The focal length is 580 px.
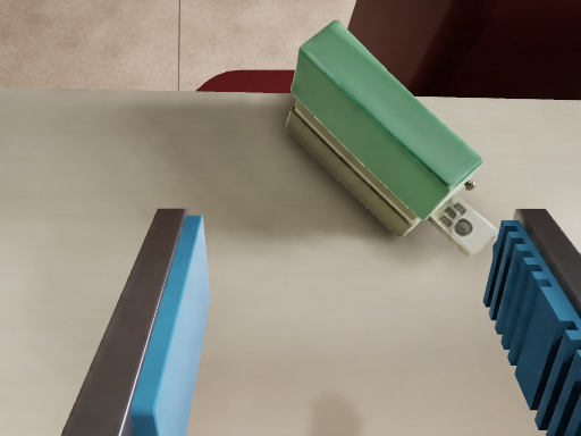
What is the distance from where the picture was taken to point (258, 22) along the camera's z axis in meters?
1.226

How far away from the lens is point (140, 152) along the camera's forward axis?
213 millimetres

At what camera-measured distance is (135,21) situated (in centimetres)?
118.0

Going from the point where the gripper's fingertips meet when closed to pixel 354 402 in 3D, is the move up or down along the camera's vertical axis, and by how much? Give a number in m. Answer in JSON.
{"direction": "down", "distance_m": 0.051}

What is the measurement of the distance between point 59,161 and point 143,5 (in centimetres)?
110.4

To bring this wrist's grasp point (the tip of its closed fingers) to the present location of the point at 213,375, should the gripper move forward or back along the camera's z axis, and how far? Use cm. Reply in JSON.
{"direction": "forward", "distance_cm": 6.7}

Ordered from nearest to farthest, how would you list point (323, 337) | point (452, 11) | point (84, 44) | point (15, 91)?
point (323, 337)
point (15, 91)
point (452, 11)
point (84, 44)

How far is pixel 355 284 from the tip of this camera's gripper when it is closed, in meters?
0.089

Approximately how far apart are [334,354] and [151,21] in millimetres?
1133

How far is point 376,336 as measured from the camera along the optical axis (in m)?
0.196

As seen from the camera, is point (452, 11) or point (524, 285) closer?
point (524, 285)

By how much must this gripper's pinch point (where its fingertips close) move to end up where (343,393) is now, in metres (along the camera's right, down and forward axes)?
(0.005, 0.049, 0.070)

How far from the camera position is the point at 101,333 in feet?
0.602

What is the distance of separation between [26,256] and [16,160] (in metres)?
0.037

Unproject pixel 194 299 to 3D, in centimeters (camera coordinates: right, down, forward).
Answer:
(-1.7, 1.4, 10.1)

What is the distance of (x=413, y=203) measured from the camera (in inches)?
7.40

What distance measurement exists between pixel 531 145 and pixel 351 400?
133mm

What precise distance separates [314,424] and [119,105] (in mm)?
136

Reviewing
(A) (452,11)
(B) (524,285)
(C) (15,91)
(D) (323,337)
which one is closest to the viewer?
(B) (524,285)

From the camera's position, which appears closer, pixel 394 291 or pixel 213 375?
pixel 213 375

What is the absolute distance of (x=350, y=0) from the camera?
1.292m

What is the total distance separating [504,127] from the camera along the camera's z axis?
243 millimetres

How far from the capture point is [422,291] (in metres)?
0.206

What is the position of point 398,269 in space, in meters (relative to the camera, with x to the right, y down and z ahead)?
(0.039, 0.019, 0.208)

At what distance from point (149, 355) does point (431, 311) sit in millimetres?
142

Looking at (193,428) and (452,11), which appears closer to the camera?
(193,428)

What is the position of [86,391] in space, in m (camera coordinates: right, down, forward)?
(-0.026, 0.022, 0.073)
